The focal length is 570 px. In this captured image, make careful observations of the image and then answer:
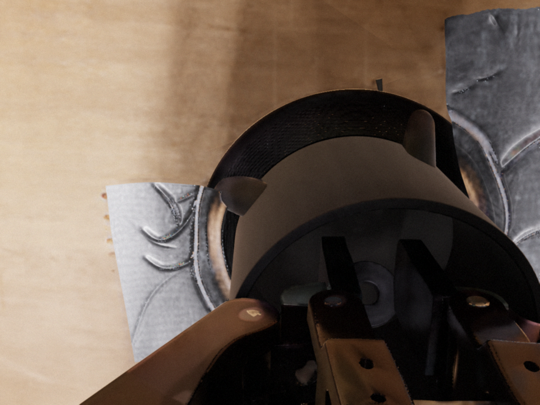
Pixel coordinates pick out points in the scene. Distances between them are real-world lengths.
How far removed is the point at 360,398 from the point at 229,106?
122 millimetres

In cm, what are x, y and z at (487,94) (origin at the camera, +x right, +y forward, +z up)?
(7.1, 18.8, 3.6)

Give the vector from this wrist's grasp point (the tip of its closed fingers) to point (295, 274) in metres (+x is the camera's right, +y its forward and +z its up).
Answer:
(-0.020, 0.033, -0.005)

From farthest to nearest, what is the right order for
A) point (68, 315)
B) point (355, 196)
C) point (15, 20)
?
point (68, 315) > point (15, 20) > point (355, 196)

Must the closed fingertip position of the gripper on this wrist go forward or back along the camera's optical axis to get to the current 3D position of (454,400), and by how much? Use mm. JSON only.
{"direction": "back", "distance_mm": 49}

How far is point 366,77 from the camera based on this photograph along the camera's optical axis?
0.186 meters

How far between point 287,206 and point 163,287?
0.083m

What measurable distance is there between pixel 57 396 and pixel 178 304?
0.210ft

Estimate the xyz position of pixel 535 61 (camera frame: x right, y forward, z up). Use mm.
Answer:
(86, 184, 45)

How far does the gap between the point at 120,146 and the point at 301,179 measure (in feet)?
0.230

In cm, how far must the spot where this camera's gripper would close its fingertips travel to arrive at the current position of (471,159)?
5.4

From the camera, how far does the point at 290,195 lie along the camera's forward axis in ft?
0.495

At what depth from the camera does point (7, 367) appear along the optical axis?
0.721 feet

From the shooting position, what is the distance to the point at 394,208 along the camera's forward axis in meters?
0.128

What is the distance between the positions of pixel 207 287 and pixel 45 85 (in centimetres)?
8.7

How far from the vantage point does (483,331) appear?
113 mm

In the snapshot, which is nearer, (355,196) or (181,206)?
(355,196)

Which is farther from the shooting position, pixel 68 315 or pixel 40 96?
pixel 68 315

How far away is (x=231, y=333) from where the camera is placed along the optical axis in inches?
4.34

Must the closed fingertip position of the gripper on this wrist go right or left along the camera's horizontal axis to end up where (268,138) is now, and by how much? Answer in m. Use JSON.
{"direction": "left", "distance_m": 0.030}

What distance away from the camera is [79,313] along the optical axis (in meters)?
0.213

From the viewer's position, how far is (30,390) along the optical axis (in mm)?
223

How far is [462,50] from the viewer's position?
183mm

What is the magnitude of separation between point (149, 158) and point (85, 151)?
2.1cm

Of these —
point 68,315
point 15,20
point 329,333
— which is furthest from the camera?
point 68,315

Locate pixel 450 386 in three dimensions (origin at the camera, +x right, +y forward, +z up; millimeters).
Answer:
(41, 129, -42)

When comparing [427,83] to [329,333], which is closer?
[329,333]
